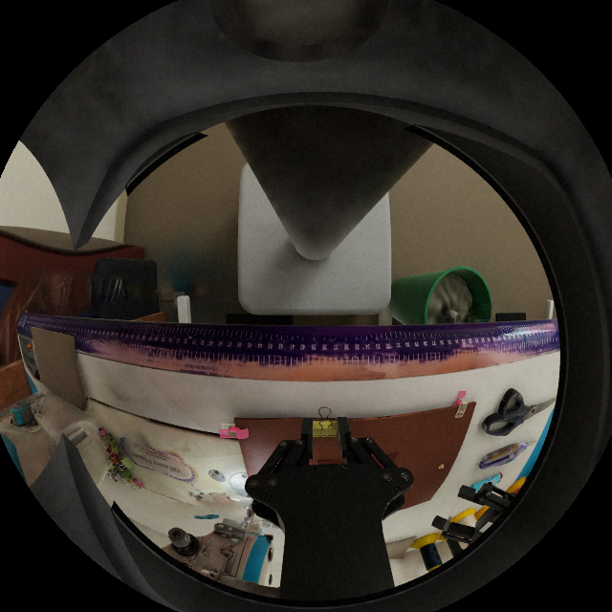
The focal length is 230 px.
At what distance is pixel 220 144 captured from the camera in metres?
0.853

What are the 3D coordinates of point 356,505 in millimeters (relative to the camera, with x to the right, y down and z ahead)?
(24, 94, 77)

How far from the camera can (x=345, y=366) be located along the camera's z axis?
19.8cm

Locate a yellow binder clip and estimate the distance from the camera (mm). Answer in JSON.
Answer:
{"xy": [319, 429], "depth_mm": 158}

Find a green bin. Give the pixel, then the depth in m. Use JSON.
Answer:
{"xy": [414, 308], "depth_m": 0.614}

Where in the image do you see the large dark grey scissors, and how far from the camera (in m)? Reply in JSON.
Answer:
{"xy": [501, 413], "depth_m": 0.190}

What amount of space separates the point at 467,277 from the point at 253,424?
69.7 centimetres

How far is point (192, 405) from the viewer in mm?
206

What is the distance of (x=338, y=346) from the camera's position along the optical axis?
0.670 ft

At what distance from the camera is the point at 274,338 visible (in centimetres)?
21.1

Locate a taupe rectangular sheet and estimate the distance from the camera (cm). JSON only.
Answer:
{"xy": [56, 356], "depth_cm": 20.2}

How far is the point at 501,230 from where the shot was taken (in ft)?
2.848

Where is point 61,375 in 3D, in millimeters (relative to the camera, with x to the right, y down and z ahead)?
(-400, 113, 206)

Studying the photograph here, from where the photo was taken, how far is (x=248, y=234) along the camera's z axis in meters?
0.654

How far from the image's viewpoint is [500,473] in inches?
8.48

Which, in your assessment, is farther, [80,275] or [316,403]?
[80,275]

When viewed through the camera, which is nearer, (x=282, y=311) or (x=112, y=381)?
(x=112, y=381)

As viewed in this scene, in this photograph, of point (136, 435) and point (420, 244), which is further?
point (420, 244)

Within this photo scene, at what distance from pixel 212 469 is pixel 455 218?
1.228 m

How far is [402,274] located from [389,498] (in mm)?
948

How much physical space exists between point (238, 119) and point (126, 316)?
0.972m
